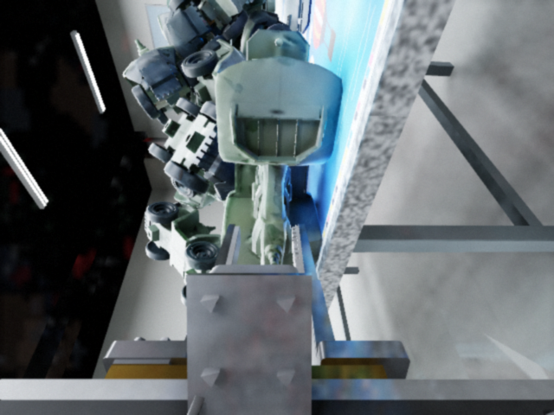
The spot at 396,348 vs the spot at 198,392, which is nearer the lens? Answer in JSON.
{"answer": "spot at 198,392"}
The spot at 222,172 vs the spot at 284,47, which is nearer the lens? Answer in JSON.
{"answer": "spot at 284,47"}
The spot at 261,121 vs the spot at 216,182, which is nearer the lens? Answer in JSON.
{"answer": "spot at 261,121"}
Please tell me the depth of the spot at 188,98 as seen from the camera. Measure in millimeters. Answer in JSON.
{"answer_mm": 502}
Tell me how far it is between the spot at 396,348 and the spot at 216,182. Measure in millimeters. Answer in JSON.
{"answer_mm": 231}
